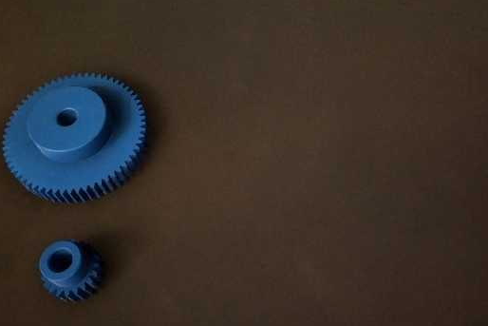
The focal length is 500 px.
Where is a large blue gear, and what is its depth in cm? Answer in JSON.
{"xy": [90, 128], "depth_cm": 21.0}
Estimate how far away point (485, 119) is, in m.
0.240
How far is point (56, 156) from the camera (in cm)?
20.9
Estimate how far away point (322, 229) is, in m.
0.212
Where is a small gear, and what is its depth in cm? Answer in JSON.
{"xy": [70, 273], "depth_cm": 18.1}
